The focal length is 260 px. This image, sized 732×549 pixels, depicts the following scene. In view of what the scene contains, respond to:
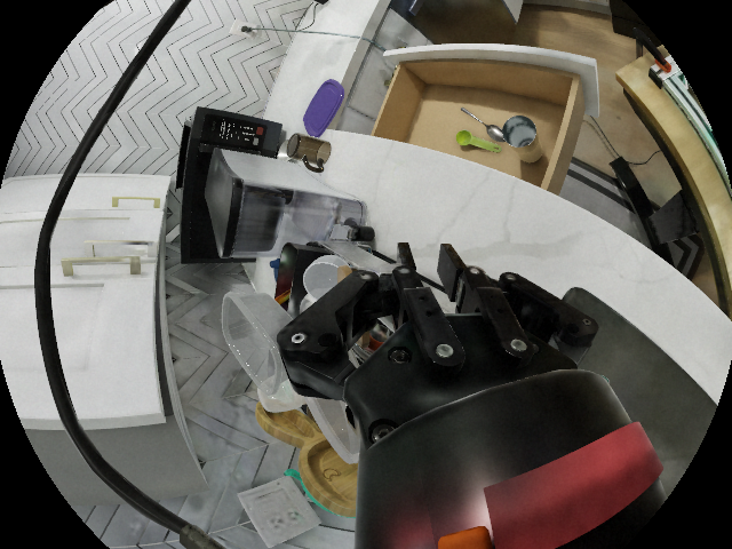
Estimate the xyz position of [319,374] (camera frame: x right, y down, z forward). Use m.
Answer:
(-0.015, 0.031, 0.076)

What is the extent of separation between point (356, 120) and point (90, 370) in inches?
31.53

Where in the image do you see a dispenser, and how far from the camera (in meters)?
(223, 190), 0.357 meters

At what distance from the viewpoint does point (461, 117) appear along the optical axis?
53.7cm

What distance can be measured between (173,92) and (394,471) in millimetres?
1293

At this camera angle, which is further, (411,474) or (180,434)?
(180,434)

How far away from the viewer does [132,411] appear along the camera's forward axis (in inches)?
5.58

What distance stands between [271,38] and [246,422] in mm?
1448

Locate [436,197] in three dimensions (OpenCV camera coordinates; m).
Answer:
(0.109, -0.119, 0.378)

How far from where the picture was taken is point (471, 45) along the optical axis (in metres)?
0.34

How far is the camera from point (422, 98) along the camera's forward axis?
61.6 centimetres

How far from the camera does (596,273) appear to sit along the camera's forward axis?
0.21m

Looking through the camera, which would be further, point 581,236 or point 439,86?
point 439,86

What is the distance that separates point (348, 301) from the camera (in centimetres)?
10.2

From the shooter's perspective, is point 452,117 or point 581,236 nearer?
point 581,236

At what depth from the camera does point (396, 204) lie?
438 mm

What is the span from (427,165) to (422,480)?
16.63 inches

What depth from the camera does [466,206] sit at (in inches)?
13.48

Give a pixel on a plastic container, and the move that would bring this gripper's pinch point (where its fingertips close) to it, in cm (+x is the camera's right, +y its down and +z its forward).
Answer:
(296,208), offset (-14.4, -9.2, 21.4)

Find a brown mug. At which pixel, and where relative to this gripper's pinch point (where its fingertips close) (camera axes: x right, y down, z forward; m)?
(308, 150), offset (-0.170, -0.276, 0.372)
